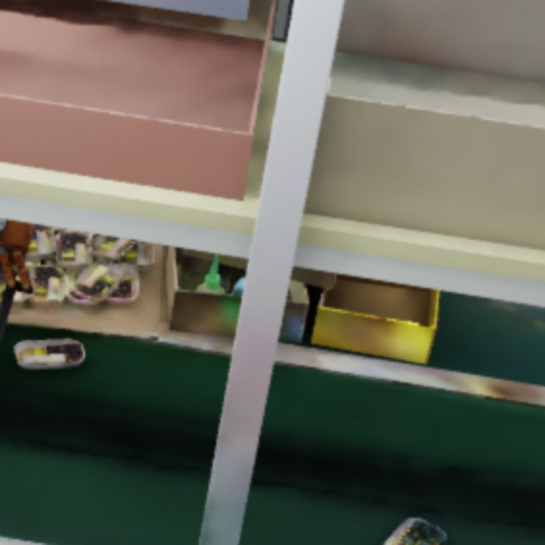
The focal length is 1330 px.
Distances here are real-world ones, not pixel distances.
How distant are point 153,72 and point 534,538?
26.80 inches

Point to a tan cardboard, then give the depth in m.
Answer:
(122, 319), 1.754 m

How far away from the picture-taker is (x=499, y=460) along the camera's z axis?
164.7 centimetres

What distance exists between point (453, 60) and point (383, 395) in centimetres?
45.9

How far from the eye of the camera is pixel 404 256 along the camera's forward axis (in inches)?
46.25

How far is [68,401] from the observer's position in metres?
1.613

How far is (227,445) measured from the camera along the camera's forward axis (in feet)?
4.177

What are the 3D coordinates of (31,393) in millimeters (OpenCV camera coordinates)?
(-295, 148, 1614)

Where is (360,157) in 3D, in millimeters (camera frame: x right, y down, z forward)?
(76, -99, 1150)

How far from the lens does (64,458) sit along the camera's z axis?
152.6cm

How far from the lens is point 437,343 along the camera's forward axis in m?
1.829

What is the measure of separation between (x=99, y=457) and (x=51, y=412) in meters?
0.095

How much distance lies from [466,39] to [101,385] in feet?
1.998

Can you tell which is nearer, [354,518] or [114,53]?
[114,53]

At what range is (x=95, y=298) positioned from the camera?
5.715 ft

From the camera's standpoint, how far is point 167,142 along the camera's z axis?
1158 mm
